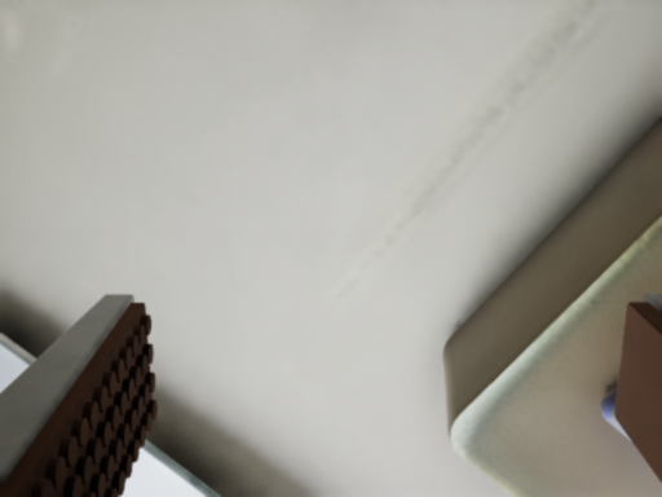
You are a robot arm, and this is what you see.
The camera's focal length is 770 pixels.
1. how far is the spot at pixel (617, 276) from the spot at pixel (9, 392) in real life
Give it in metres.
Roughly 0.106 metres.
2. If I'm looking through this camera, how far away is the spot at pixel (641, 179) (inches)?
6.0 inches.
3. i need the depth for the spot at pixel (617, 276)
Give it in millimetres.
I'd estimate 143 millimetres.
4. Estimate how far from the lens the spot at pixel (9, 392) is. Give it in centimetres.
Roughly 8.7 centimetres from the viewpoint.
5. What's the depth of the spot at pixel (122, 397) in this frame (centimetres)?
Maybe 10.2 centimetres.
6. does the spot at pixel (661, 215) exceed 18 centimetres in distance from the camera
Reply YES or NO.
NO.
